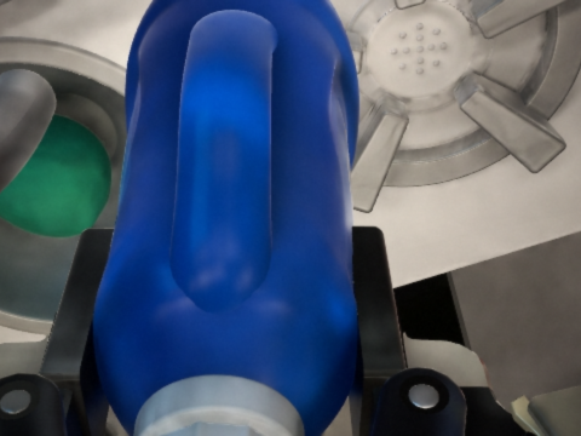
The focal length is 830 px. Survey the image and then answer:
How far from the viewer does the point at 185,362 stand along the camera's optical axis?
11.6cm

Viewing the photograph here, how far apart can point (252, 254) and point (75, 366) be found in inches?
1.23

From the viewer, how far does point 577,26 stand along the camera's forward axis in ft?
1.040

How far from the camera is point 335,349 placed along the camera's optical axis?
12.4 centimetres

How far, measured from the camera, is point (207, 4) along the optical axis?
160mm

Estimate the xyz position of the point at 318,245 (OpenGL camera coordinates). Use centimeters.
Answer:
(0.4, -0.4, -12.6)

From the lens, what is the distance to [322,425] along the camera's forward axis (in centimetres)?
12.9

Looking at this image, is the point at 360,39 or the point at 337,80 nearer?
the point at 337,80

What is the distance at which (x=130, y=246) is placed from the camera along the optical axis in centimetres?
12.4

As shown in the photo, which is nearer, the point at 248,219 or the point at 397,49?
the point at 248,219

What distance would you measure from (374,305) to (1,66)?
1.003ft

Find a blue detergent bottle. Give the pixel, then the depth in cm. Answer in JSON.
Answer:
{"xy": [248, 251], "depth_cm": 11.6}

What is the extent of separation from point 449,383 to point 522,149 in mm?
236

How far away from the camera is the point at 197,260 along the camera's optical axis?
0.115m

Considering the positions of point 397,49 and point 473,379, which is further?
point 397,49

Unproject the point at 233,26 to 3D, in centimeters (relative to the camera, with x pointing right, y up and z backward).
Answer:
(-1.0, 3.2, -13.7)

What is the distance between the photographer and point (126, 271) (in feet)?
0.398

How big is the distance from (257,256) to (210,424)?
0.079 feet
